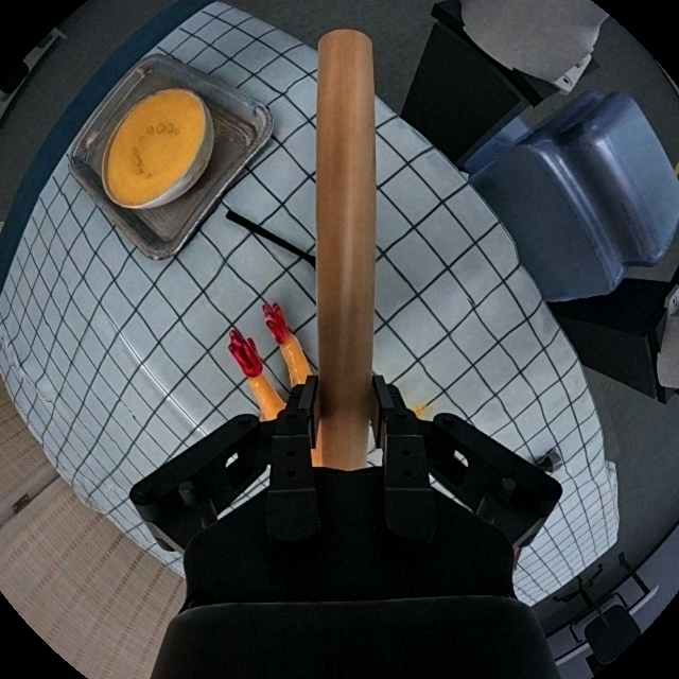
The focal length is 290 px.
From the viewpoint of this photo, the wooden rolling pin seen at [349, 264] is 11.6 cm away.
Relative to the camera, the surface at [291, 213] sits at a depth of 23.6 cm.
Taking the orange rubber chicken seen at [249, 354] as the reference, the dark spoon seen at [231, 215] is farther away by 4.7 cm.
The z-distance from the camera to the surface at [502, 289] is 24.2 cm.
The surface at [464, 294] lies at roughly 24.9 cm from the camera.
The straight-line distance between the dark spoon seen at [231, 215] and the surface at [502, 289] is 25.8 cm.
